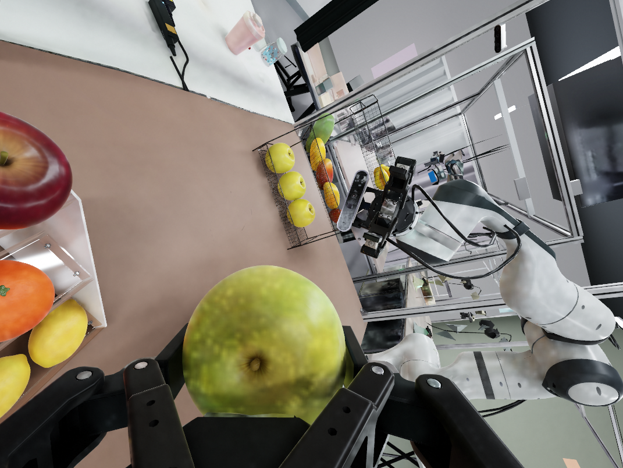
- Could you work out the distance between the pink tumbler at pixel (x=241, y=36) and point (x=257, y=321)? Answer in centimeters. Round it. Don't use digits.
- One hundred twenty-one centimetres
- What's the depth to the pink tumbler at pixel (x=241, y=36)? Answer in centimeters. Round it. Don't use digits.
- Ninety-eight centimetres
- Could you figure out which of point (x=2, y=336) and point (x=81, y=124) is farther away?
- Point (x=81, y=124)
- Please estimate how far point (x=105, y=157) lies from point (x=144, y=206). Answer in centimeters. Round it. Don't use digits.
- Eleven centimetres
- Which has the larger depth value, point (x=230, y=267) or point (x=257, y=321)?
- Point (x=230, y=267)
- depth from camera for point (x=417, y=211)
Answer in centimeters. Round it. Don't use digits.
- Fifty centimetres
